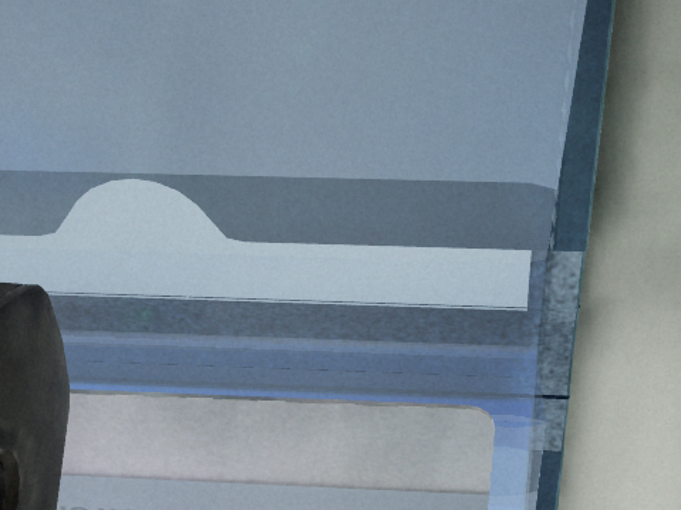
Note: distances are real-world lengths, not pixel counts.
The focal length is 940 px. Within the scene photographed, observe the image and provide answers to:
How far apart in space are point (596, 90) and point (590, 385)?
4.1 centimetres

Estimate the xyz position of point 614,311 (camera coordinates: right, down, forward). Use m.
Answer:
(0.034, 0.007, 0.116)

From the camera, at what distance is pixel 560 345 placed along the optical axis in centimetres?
11.6

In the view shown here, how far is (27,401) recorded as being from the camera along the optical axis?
0.076m

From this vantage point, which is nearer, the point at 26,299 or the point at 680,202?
the point at 26,299

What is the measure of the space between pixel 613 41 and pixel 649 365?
0.043 meters

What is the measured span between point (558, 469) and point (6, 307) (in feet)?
0.258

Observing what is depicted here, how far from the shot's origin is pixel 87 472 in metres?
0.115

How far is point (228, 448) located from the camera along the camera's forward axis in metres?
0.110

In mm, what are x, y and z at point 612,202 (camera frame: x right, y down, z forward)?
(32, -6, 109)

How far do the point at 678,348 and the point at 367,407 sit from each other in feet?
0.137

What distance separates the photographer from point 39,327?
0.080 metres

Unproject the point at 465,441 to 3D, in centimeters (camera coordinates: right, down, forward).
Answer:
(1.4, 2.1, 10.6)

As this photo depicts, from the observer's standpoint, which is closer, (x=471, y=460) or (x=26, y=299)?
(x=26, y=299)

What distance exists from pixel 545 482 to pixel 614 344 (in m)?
0.022

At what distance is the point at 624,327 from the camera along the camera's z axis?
11.7cm

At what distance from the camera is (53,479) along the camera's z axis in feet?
0.271

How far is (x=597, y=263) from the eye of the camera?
113mm

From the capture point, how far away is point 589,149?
10.2cm

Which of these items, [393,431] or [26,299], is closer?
[26,299]
